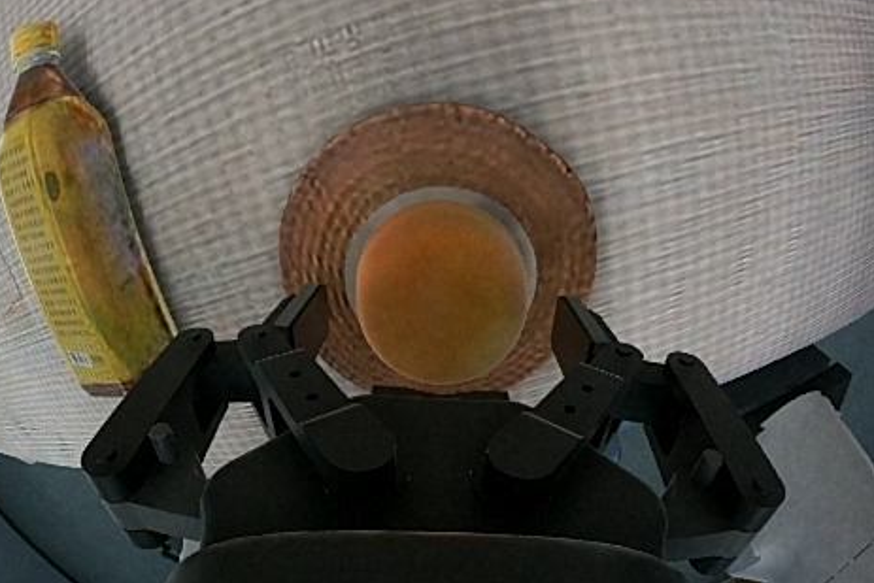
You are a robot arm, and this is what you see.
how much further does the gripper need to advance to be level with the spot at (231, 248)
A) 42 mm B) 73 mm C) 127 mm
A)
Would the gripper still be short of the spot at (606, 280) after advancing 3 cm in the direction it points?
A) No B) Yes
B)
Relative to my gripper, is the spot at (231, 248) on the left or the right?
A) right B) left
B)
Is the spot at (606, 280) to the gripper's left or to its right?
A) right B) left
A)
